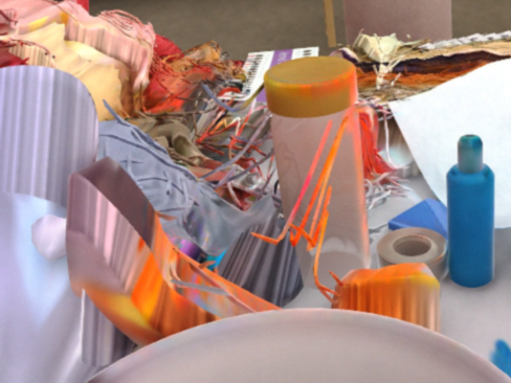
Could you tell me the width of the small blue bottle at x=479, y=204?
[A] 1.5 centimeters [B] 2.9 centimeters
B
